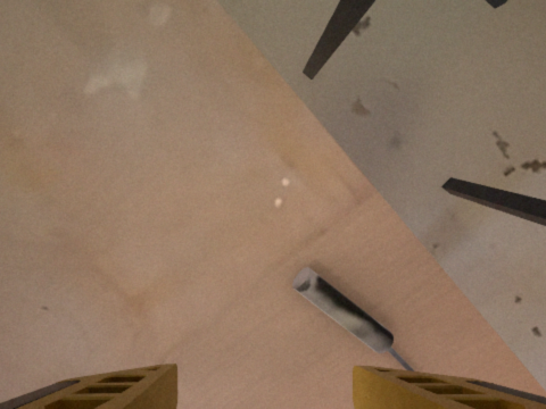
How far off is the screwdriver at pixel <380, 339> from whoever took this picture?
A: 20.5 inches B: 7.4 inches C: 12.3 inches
C: 12.3 inches
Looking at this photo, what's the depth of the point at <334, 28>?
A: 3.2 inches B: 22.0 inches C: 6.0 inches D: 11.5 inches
B: 22.0 inches
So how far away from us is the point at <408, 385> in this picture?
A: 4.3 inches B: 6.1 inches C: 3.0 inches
C: 3.0 inches
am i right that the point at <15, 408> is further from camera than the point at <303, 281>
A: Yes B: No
B: No
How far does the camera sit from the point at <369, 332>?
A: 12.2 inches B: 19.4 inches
A: 12.2 inches
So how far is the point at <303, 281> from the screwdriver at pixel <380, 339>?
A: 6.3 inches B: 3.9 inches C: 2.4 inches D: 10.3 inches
B: 3.9 inches
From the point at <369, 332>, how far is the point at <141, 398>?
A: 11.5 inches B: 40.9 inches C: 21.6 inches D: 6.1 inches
A: 11.5 inches
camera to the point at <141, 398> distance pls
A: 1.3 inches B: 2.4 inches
B: 2.4 inches
